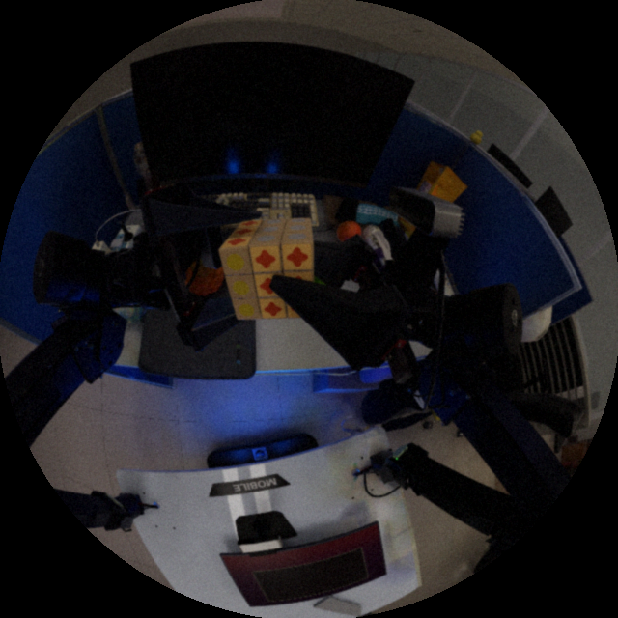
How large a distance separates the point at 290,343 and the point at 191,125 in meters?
0.569

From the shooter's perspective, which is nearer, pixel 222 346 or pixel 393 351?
pixel 393 351

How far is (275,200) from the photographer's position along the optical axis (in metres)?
0.615

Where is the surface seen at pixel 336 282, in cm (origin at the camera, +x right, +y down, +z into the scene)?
(2.7, -2.6, 21.1)

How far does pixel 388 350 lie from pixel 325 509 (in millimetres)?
471

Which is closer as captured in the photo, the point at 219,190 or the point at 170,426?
the point at 219,190

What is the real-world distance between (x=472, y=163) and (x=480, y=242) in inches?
11.56

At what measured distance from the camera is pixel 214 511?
28.6cm

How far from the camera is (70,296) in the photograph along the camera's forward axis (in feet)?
0.325

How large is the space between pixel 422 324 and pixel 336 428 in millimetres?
1135

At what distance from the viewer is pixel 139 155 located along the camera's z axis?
1.162 ft

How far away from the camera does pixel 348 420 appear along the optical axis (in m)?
1.119

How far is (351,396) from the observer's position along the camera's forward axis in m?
1.185

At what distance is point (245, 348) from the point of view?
44.1 centimetres

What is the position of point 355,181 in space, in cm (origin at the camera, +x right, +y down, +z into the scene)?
(13.4, -36.6, 53.2)

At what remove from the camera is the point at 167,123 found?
0.275m

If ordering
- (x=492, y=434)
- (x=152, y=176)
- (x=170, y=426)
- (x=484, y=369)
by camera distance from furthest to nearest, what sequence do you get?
(x=170, y=426)
(x=484, y=369)
(x=492, y=434)
(x=152, y=176)

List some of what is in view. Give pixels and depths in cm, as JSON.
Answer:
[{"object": "black monitor", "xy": [275, 104], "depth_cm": 30.8}, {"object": "puzzle cube", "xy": [262, 242], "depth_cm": 12.1}]
